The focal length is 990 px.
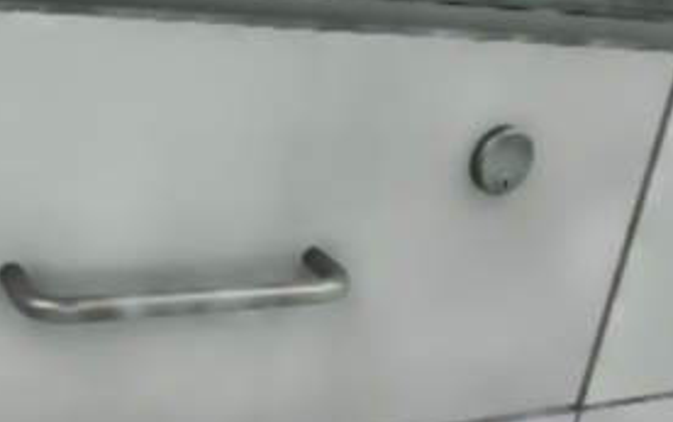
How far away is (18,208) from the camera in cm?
27.6

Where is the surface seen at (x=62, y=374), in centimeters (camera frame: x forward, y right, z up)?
(30.2, -8.6, -5.1)

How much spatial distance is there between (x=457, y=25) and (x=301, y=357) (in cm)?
12.9

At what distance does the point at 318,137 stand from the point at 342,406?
0.108 m

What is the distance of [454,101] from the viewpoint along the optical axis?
34.2 centimetres

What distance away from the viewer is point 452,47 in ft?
1.093

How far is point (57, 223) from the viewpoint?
0.930 ft

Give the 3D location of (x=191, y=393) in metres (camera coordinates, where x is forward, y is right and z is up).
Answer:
(0.330, -0.049, -0.062)

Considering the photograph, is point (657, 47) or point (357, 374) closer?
point (357, 374)

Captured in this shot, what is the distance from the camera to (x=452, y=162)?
351 mm

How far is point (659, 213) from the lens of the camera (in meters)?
0.413

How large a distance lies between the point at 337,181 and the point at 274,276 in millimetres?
38

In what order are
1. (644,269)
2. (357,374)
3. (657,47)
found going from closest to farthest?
1. (357,374)
2. (657,47)
3. (644,269)

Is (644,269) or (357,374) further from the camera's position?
(644,269)

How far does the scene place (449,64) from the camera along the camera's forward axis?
33.5 cm

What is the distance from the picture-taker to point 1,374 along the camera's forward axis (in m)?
0.291

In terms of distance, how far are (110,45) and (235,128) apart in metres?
0.048
